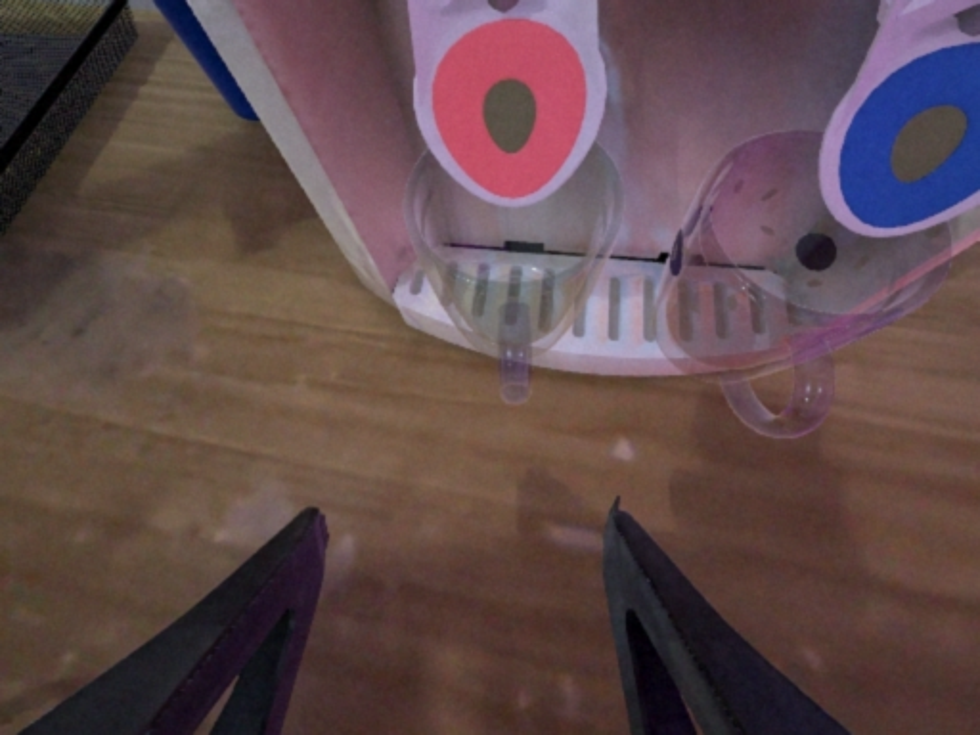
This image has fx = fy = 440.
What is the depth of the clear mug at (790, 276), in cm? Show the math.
True size ≈ 6.4 cm
Opposite edges: (695, 197), (863, 336)
Apparent size = √((863 − 695)² + (336 − 197)²) = 218 px
Depth = focal length × true size ÷ apparent size = 440 × 6.4 ÷ 218 = 12.9 cm
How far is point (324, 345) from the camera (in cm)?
24.7
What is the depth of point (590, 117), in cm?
10.2
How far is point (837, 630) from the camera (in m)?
0.182
